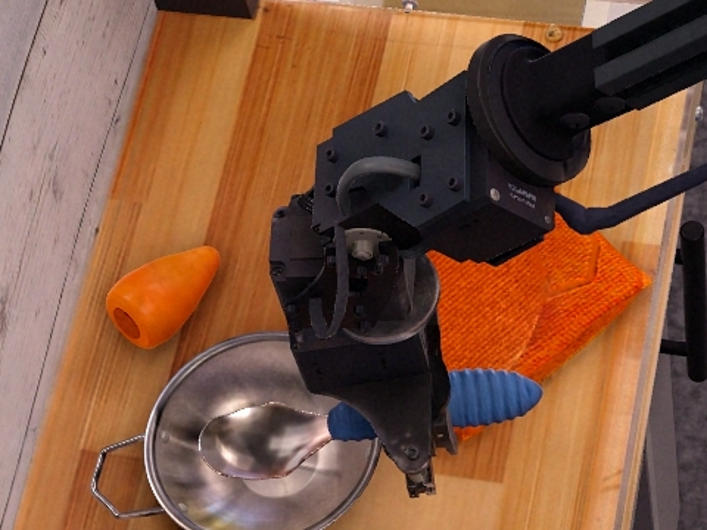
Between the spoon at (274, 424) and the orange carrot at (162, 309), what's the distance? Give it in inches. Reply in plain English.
Straight line: 3.4 in.

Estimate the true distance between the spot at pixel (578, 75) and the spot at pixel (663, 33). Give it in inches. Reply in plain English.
Just about 1.2 in.

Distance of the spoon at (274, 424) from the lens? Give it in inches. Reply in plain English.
36.3 in.

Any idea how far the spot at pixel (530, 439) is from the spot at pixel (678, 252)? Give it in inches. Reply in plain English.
Roughly 9.0 in in a straight line.

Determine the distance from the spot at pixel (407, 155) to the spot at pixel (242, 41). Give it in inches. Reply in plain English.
14.1 in

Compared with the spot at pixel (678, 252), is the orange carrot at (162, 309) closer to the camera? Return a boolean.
true

